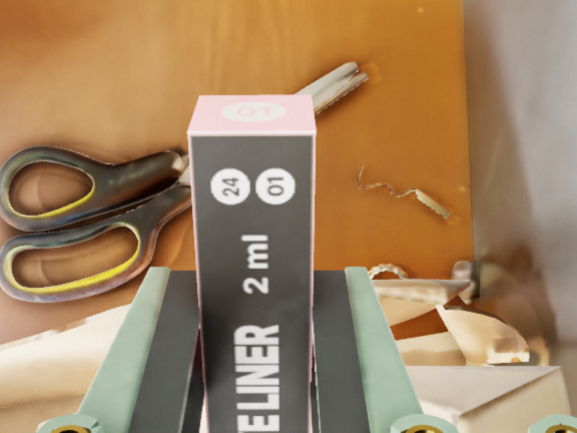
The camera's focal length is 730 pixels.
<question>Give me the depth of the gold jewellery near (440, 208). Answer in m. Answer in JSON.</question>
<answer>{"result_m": 0.366}</answer>
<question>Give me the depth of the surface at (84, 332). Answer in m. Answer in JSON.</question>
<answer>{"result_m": 0.270}</answer>
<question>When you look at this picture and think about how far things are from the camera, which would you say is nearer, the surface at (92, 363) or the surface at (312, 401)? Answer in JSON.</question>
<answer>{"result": "surface at (312, 401)"}</answer>
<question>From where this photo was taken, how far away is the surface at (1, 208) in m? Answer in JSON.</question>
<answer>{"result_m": 0.355}</answer>
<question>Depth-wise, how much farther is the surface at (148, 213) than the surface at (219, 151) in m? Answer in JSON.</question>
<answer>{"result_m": 0.229}</answer>
